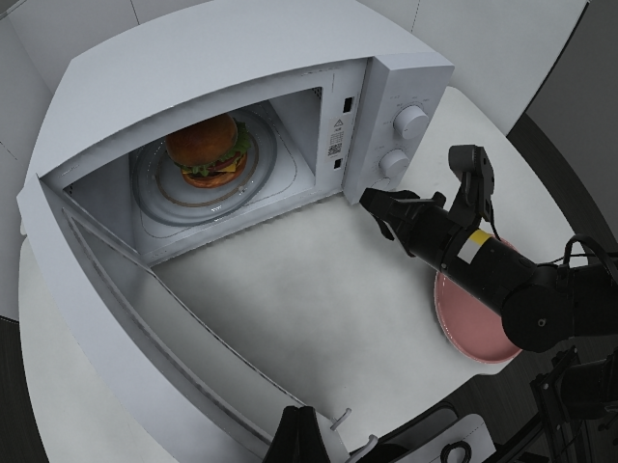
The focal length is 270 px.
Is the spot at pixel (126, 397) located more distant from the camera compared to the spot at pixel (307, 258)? No.
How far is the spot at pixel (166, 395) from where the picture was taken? Approx. 9.6 cm.
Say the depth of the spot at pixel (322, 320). Approx. 35.7 cm.
